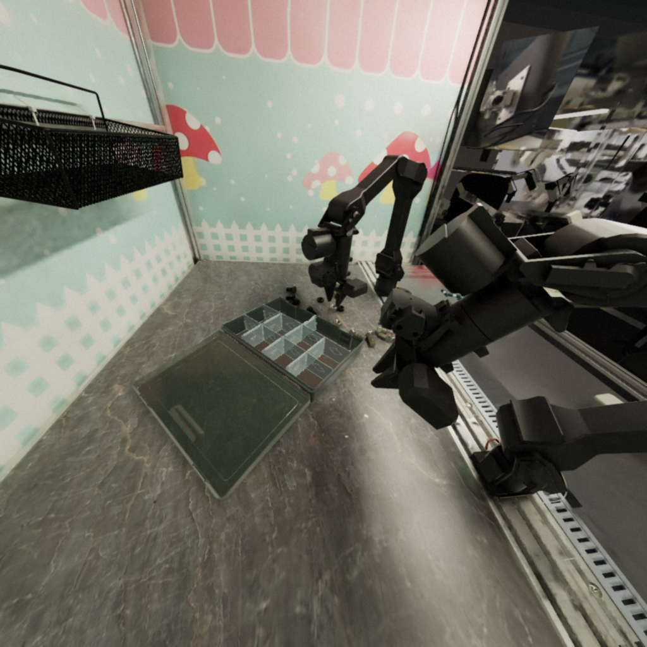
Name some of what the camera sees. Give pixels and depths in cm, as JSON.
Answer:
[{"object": "black wire basket", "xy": [46, 184], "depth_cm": 34.4}, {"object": "compartment container", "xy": [290, 347], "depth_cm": 52.7}]

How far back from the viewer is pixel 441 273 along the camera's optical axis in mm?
225

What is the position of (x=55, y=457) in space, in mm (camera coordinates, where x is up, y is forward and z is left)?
(-206, 351, 414)

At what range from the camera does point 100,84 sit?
537mm

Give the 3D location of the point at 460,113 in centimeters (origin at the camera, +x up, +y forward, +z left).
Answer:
(73.9, 80.0, -48.1)

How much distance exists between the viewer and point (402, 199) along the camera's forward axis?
64.3 centimetres

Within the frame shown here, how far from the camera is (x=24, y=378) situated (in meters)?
0.387

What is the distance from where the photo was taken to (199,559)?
0.906 ft

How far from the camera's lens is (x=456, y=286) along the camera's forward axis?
8.81 inches

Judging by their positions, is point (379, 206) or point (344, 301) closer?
point (344, 301)

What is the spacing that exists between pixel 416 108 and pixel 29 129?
0.996m

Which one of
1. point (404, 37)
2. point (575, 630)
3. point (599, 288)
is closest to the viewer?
point (599, 288)

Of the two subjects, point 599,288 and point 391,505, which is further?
point 391,505

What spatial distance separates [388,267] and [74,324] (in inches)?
31.52

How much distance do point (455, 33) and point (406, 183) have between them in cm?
54.0

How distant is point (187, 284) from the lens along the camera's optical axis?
80.5 cm

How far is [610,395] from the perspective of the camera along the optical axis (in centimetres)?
51.7

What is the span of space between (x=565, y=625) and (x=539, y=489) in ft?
0.456
